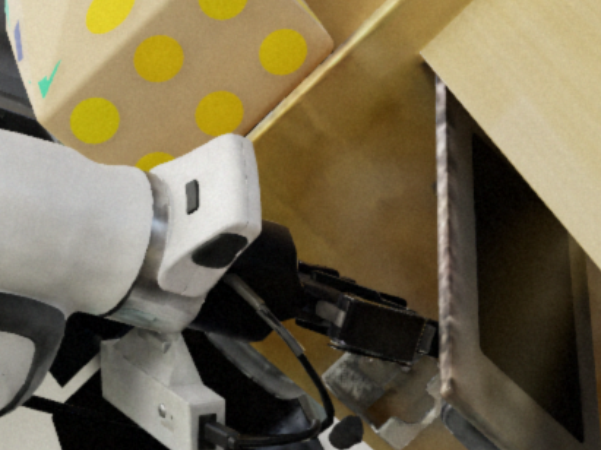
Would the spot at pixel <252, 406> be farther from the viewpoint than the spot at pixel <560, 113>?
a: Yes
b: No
a
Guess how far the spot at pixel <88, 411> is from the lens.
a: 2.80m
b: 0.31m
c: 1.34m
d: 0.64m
c
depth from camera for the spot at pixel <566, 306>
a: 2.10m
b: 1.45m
b
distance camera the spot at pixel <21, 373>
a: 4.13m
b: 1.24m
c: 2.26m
b
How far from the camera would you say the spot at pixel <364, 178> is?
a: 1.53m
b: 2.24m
a
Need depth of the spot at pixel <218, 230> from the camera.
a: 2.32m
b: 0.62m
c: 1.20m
c
